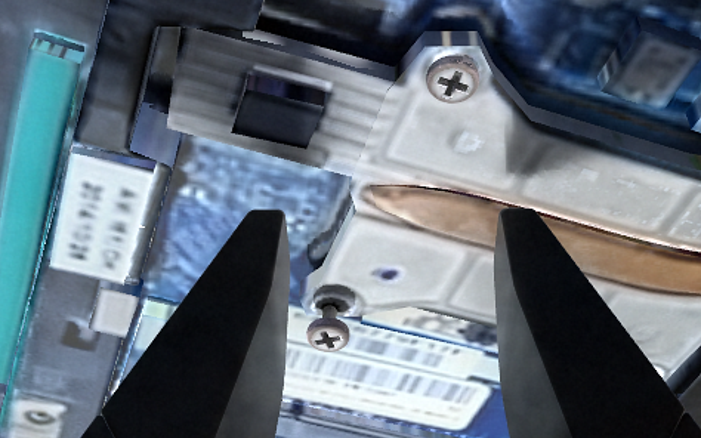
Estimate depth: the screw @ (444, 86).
11.0 cm
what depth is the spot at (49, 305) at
13.9 cm
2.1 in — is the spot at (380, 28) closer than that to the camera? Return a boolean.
false
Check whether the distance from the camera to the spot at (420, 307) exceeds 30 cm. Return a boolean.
false
